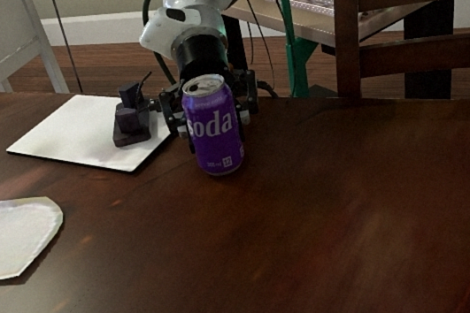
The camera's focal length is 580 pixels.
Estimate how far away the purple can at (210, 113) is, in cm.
76.4
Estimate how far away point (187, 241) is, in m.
0.71
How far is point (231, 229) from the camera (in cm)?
70.2
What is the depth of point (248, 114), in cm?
78.6
